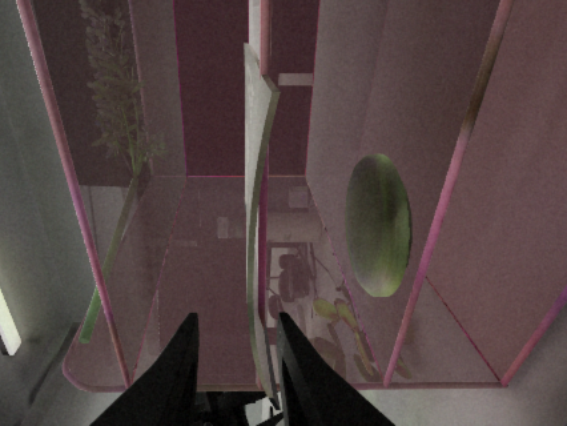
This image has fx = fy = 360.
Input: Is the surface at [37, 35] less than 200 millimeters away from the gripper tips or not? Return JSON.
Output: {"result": true}
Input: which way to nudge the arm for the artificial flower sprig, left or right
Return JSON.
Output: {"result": "left"}
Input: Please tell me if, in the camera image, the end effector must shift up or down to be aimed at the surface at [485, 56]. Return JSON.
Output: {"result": "up"}
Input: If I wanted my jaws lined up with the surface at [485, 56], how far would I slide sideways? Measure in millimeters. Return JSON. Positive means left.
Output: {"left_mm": -83}
